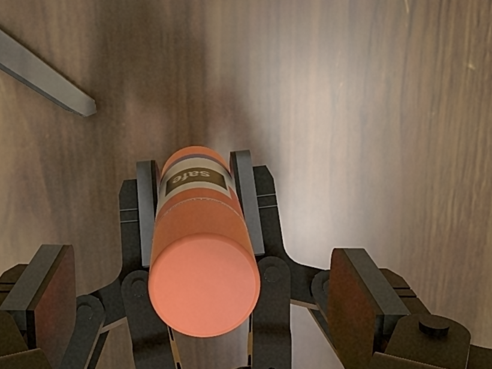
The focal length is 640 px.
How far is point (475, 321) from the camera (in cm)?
36.4
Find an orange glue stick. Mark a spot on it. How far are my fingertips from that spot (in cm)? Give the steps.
Where the fingertips would meet: at (202, 285), depth ≈ 15.5 cm
Orange glue stick: at (199, 166), depth ≈ 21.3 cm
Ahead = object depth − fingertip depth = 21.3 − 15.5 = 5.8 cm
Right of the fingertips ≈ -0.1 cm
Down from the fingertips ≈ -3.0 cm
Total distance = √(ahead² + right² + down²) = √(5.8² + (-0.1)² + (-3.0)²) = 6.5 cm
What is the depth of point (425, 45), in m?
0.33
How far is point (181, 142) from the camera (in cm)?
33.5
